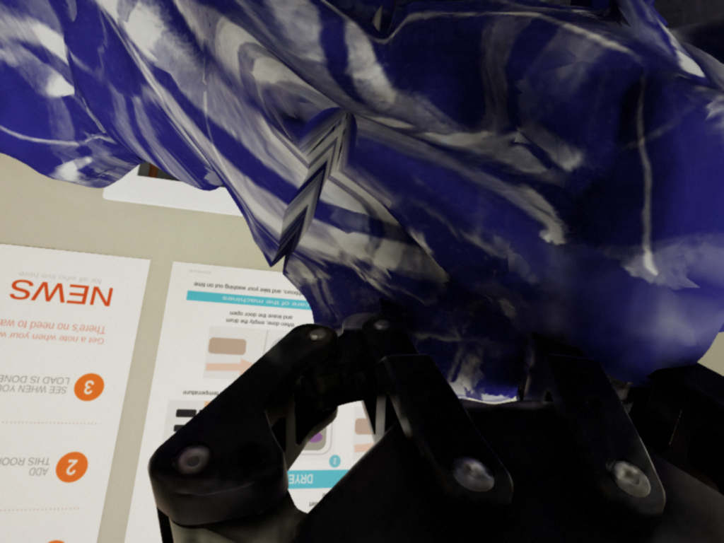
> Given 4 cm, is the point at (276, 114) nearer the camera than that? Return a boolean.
False
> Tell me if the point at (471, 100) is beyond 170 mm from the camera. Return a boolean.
False
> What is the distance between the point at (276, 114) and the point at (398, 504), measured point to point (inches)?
2.9 in.
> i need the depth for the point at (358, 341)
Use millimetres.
124 mm.
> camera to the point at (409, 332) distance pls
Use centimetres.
14.5 cm.
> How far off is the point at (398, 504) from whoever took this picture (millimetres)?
72 mm.
